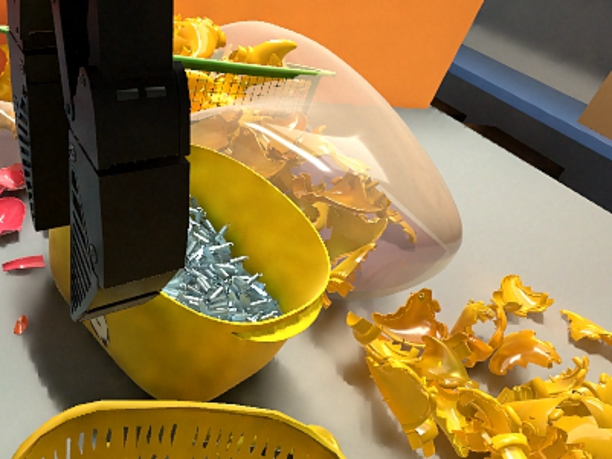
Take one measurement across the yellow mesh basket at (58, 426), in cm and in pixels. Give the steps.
True span ≈ 14.2 cm
Opposite edges: (33, 432), (317, 432)
Span in the image = 317 - 33 = 284 px
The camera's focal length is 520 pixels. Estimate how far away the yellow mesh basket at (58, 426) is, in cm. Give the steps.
Distance = focal length * true span / span in the image = 520 * 14.2 / 284 = 26.0 cm
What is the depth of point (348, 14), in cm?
91.8
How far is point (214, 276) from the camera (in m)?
0.41
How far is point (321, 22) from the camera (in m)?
0.90
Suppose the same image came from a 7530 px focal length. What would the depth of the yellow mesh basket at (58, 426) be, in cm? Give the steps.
Distance = focal length * true span / span in the image = 7530 * 14.2 / 284 = 376.5 cm
